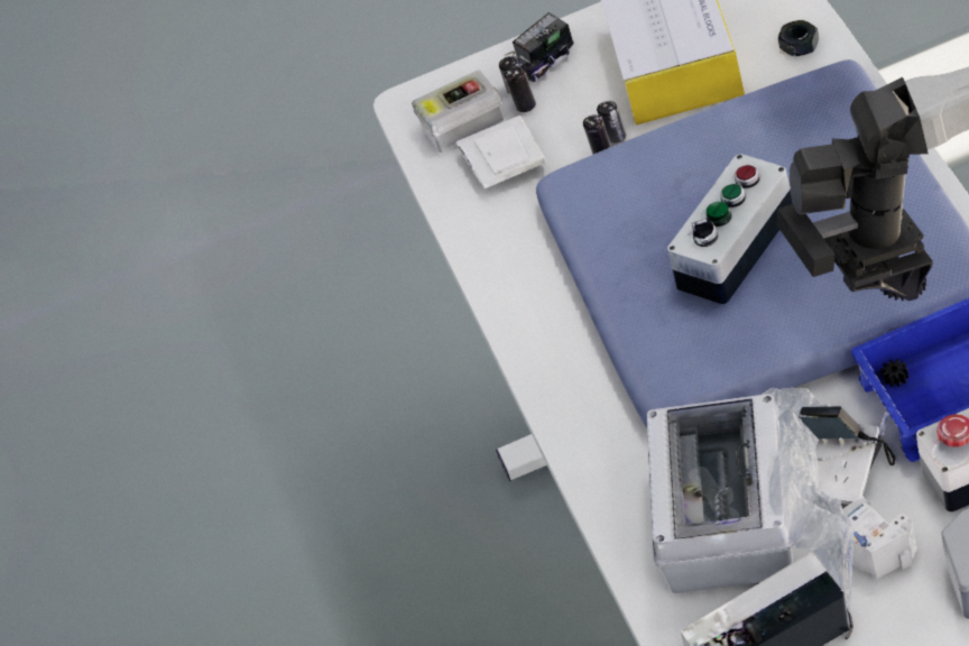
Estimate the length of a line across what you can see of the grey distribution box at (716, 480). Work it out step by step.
Real size: about 20.8 cm
Edges: (711, 401), (725, 586)
Size in pixels = sqrt((725 - 711)^2 + (586 - 401)^2) = 186 px
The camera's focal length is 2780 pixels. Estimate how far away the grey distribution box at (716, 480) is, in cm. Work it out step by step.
Depth = focal length * real size / size in pixels = 2780 * 20.8 / 186 = 310.9 cm
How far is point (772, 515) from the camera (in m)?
2.980
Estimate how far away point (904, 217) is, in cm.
309.6
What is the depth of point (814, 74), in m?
3.501
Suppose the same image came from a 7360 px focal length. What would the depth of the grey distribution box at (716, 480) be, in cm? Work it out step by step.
Depth = focal length * real size / size in pixels = 7360 * 20.8 / 186 = 823.1 cm
